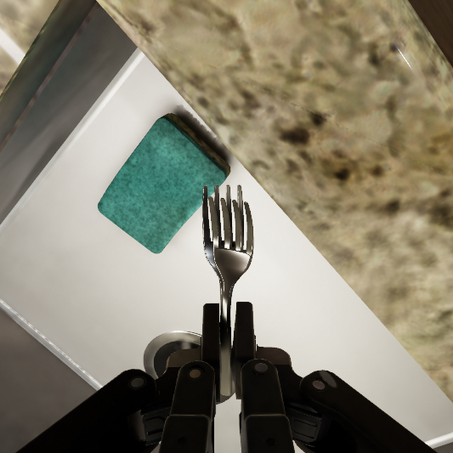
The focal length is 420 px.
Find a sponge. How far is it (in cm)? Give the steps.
Location: (167, 153)
Opposite edges: (129, 156), (193, 213)
Span in the image = √((193 - 129)² + (213 - 156)²) = 86 px
True span ≈ 7.0 cm
Distance from the camera = focal length × true span / span in the image = 420 × 7.0 / 86 = 34.2 cm
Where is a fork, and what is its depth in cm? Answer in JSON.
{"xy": [223, 259], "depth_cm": 15.7}
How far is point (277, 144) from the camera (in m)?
0.188
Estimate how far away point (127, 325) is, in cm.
46.3
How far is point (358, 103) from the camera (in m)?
0.172
